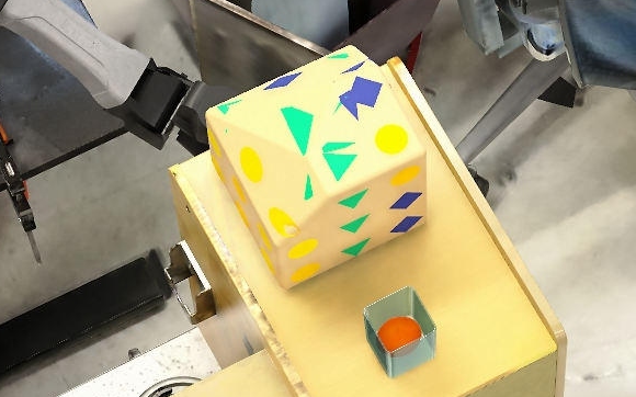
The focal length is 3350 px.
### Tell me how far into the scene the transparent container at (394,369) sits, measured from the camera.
3.51 m

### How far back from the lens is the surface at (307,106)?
3.48 m

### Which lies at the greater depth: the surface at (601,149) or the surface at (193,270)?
the surface at (601,149)

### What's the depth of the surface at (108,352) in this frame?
4.65 m

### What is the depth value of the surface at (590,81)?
4.31 m

